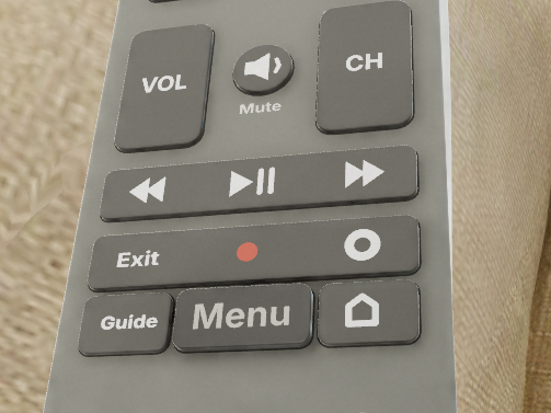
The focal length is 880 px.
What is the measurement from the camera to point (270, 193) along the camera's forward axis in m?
0.100

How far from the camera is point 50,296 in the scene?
0.231m

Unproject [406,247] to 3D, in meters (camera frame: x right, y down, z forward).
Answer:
(0.014, 0.004, 0.093)

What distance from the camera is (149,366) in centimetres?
9.3

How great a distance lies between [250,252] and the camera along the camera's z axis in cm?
9.7

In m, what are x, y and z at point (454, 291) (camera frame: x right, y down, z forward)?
(0.072, 0.035, 0.352)

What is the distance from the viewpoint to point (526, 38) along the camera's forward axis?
50.3 cm

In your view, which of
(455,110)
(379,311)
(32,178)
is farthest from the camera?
(455,110)

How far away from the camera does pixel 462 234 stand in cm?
36.3

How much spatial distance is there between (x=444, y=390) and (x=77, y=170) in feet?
0.584

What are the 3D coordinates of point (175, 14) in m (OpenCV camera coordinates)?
(-0.013, -0.026, 0.120)

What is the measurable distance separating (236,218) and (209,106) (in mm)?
17

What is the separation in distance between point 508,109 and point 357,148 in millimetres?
373

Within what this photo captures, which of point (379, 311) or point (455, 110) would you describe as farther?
point (455, 110)

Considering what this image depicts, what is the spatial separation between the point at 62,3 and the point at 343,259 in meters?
0.195

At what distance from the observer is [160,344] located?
3.67 inches

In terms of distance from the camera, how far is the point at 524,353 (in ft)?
1.559

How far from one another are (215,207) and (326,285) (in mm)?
17

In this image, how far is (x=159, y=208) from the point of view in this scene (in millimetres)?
103

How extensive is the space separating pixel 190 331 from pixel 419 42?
0.045m

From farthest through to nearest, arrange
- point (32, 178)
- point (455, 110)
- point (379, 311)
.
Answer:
point (455, 110)
point (32, 178)
point (379, 311)

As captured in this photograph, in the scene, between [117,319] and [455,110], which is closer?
[117,319]
